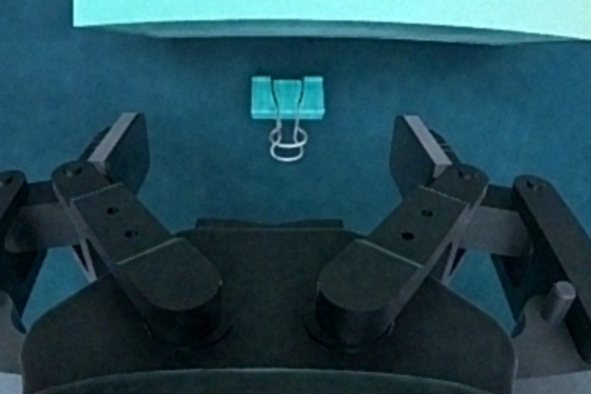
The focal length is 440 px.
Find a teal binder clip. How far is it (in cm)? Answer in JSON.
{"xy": [265, 100], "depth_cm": 19.2}
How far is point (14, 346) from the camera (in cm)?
6.3
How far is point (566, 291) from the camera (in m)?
0.065
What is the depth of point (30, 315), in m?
0.231
